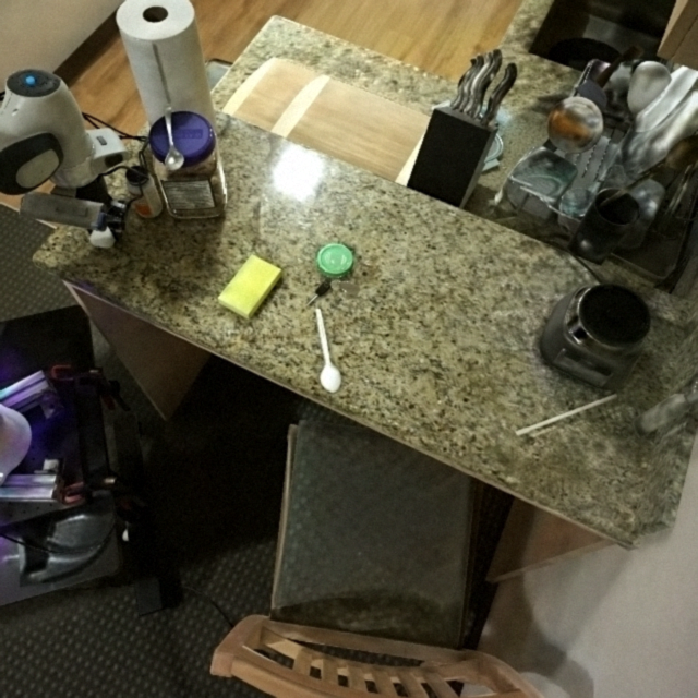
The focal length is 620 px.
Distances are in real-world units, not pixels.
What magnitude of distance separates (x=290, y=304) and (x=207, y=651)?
117.2cm

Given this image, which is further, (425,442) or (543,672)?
(543,672)

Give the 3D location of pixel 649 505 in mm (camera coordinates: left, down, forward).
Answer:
(-478, 249, 980)

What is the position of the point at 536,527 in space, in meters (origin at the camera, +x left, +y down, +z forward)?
(-0.481, 0.459, 1.585)

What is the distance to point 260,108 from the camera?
1.487 metres

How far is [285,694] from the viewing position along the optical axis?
2.707 feet

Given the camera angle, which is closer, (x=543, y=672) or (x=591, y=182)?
(x=543, y=672)

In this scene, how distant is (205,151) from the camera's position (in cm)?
109.1

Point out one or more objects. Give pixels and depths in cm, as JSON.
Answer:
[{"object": "knife block", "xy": [470, 134], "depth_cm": 124.8}, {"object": "jar", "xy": [208, 200], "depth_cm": 118.2}, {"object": "grey round appliance", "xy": [602, 319], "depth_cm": 104.9}, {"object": "yellow sponge", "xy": [253, 289], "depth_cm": 114.6}, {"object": "wooden chair", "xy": [337, 550], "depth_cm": 128.4}, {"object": "keys", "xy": [345, 285], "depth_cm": 117.7}]

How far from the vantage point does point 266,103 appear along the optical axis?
1.495 meters

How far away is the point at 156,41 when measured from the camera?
1050 millimetres

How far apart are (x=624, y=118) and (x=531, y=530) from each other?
3.463ft

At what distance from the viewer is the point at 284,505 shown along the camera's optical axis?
1.387 m

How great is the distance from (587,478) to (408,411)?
1.052ft

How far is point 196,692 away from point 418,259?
53.97 inches

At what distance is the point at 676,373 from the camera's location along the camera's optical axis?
1112 mm

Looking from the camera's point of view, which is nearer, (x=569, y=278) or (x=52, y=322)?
(x=569, y=278)

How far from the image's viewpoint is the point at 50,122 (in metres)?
0.882
